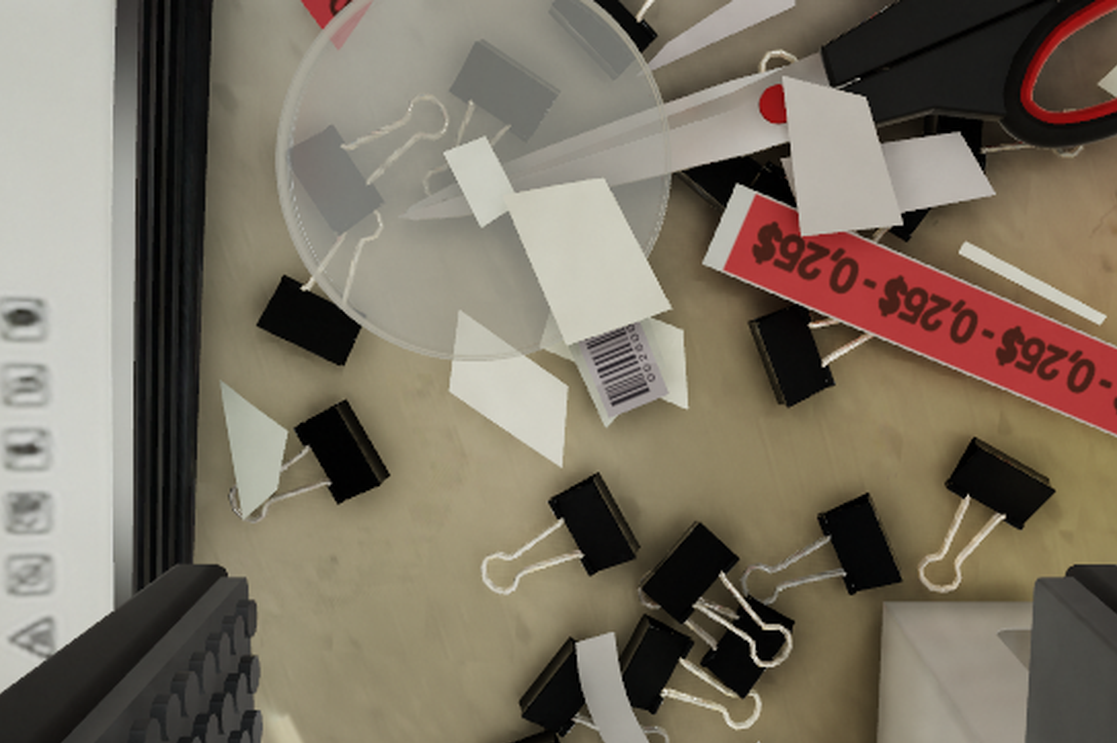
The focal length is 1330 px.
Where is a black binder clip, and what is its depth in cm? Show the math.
Pixel: (1017, 489)
Edges: (934, 590), (1016, 460)
Apparent span = √((1016 − 934)² + (590 − 460)²) = 154 px
Physical span ≈ 4.5 cm
Depth = focal length × physical span / apparent span = 1330 × 4.5 / 154 = 38.9 cm
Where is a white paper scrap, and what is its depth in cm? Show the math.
Pixel: (614, 282)
Edges: (558, 185), (619, 328)
Apparent span = √((619 − 558)² + (328 − 185)²) = 155 px
Physical span ≈ 4.0 cm
Depth = focal length × physical span / apparent span = 1330 × 4.0 / 155 = 34.3 cm
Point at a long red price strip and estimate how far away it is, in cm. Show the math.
Pixel: (875, 286)
Edges: (982, 379), (1014, 304)
Apparent span = √((1014 − 982)² + (379 − 304)²) = 82 px
Physical span ≈ 2.2 cm
Depth = focal length × physical span / apparent span = 1330 × 2.2 / 82 = 35.7 cm
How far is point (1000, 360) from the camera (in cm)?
36.9
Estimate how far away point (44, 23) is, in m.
0.302
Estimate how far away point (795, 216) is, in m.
0.354
